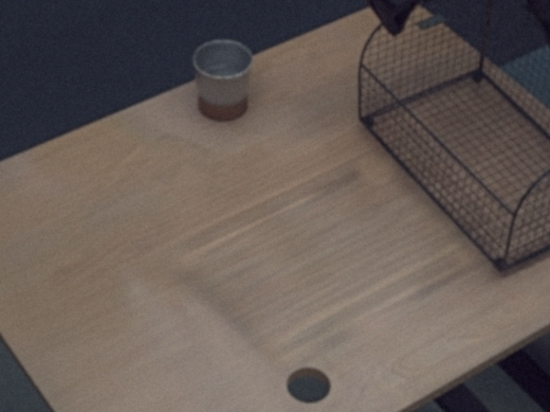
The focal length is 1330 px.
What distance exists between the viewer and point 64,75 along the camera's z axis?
2759 millimetres

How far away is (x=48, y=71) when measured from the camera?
2.77 metres

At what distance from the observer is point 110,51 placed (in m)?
2.82

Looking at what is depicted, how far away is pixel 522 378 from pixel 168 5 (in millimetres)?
1243

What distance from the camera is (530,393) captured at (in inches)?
84.37

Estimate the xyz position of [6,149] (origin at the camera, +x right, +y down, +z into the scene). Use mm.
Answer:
(-527, -112, 2598)

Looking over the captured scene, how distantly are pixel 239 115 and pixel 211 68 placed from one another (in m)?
0.08

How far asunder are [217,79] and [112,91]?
1028 millimetres

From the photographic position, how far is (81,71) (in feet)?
9.08

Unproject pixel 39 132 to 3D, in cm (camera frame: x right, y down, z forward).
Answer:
(-46.8, -14.7, 263.5)

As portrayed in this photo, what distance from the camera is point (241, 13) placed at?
292.1cm

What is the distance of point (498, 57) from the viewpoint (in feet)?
9.31

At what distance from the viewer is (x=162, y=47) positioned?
9.286 feet
